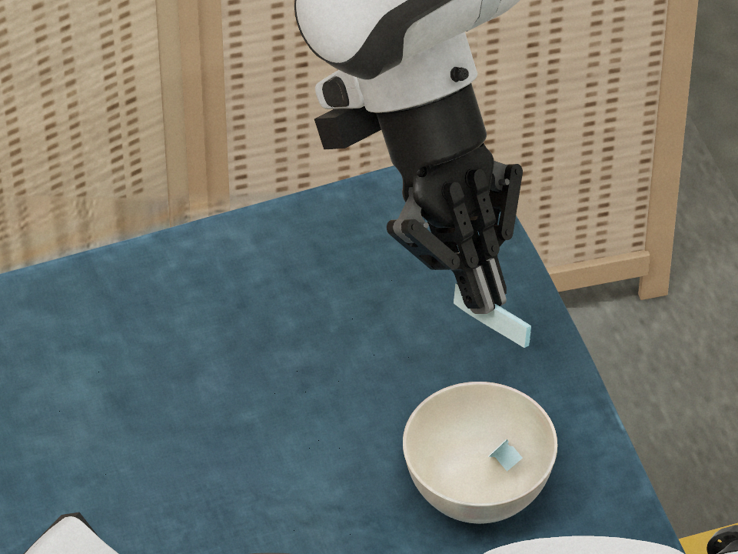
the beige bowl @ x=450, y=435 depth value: 279 centimeters
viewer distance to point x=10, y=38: 322 centimeters
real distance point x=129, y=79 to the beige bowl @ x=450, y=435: 69 centimeters
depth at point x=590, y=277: 376 centimeters
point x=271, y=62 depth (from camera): 341 centimeters
